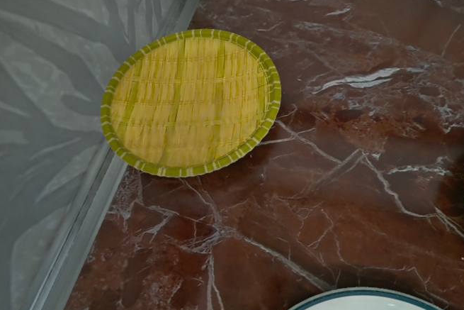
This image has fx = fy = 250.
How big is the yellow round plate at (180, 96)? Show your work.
True size ≈ 17.6 cm
Edge pixels: (103, 132), (278, 74)
Size in pixels = √((278 - 103)² + (132 - 74)²) = 184 px
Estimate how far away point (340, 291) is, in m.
0.174
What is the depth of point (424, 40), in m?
0.289
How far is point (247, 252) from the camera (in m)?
0.211
